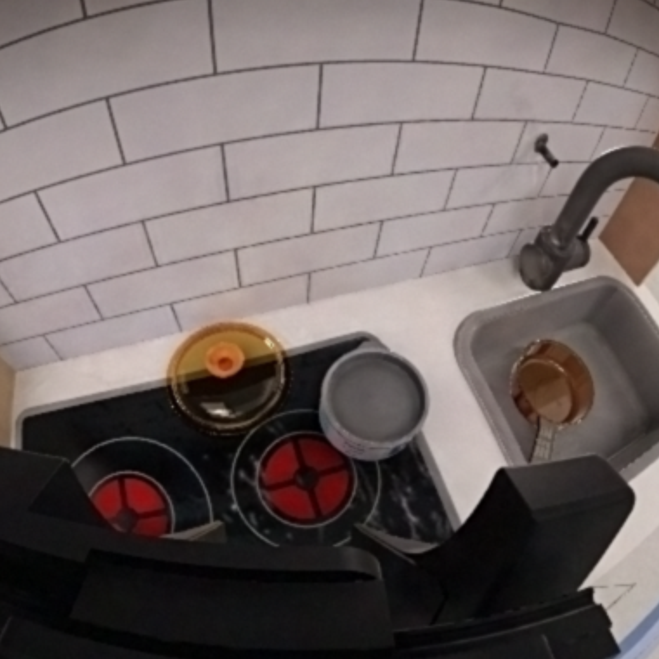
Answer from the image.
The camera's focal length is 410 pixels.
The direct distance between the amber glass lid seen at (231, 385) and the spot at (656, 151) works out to 31.8 cm.
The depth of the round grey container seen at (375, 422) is 23.9 cm.
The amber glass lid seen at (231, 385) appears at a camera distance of 24.8 cm.
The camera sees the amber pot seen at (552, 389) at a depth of 35.6 cm.
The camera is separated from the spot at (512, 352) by 37.7 cm.
